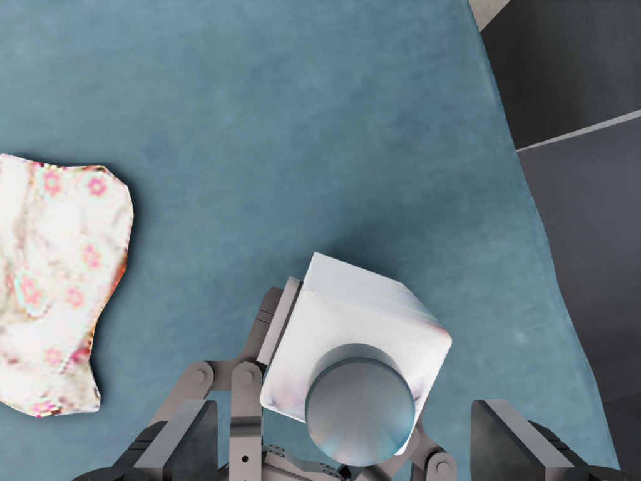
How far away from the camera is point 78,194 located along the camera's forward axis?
0.323 meters

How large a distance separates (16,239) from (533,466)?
1.059 feet

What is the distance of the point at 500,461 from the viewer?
0.107m

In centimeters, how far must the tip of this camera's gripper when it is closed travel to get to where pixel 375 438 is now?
3.1

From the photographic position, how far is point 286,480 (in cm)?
21.2

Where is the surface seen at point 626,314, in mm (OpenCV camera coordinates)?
(529, 127, 935)

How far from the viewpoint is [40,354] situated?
0.322m

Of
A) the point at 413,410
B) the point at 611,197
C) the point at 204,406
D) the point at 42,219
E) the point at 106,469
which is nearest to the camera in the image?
the point at 106,469

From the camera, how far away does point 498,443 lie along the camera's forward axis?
0.355 ft

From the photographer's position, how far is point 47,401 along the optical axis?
335 mm

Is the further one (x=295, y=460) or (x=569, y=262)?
(x=569, y=262)

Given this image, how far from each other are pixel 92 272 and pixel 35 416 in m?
0.102

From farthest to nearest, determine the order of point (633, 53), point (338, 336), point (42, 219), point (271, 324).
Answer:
point (633, 53) > point (42, 219) > point (271, 324) > point (338, 336)

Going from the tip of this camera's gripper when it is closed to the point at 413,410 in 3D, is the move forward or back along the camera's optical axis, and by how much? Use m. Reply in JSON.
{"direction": "forward", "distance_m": 0.028}

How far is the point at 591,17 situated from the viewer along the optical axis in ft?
1.334

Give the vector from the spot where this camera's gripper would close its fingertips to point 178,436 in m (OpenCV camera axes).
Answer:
(-0.033, -0.010, -0.023)

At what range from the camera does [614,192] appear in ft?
3.038

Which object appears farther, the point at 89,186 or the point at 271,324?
the point at 89,186

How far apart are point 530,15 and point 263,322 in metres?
0.419

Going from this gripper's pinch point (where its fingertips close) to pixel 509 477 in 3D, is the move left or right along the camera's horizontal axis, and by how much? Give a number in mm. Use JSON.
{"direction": "right", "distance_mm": 30}

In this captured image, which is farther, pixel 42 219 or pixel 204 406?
pixel 42 219

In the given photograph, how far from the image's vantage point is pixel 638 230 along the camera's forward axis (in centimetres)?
93.0

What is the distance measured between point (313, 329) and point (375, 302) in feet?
0.136

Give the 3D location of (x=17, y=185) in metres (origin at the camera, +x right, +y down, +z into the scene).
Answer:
(-0.184, -0.034, 0.328)

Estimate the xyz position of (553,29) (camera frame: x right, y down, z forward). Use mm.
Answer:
(199, -181, 463)

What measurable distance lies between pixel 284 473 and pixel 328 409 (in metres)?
0.076
